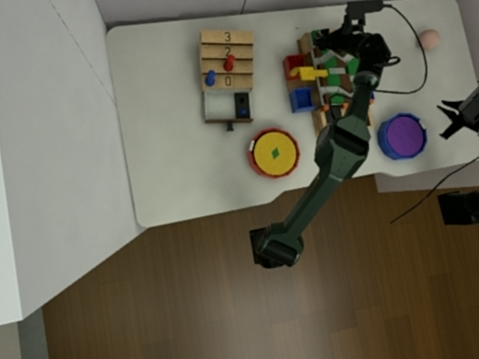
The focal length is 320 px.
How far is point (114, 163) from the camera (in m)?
0.72
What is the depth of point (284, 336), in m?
1.66
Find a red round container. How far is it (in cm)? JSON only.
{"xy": [251, 159], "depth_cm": 91.8}
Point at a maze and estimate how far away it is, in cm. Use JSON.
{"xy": [315, 95], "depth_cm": 100.7}
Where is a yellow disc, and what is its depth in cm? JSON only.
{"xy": [276, 159], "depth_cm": 92.9}
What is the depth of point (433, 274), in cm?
183.9
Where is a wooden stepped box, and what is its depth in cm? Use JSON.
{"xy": [236, 97], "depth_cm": 94.5}
